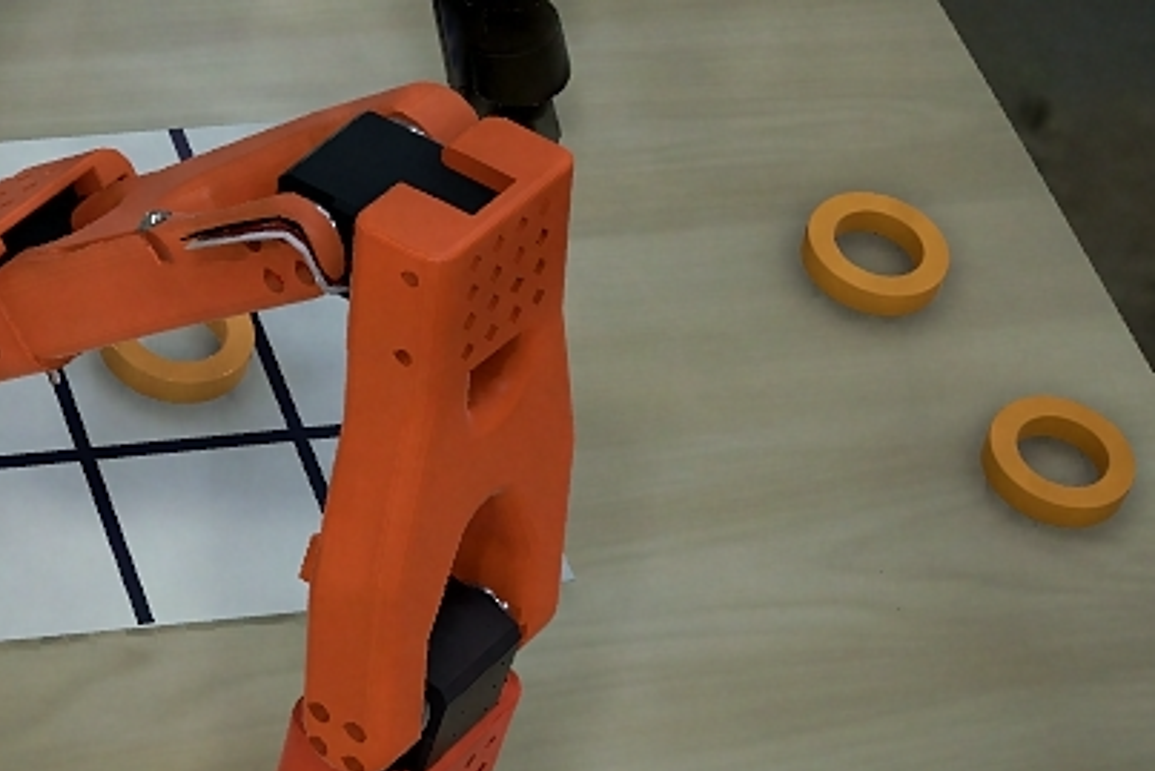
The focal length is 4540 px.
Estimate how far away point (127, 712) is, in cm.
115.7
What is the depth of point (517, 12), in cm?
128.3
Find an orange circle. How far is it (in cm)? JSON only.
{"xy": [841, 213], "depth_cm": 132.0}
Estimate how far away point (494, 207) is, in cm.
91.6
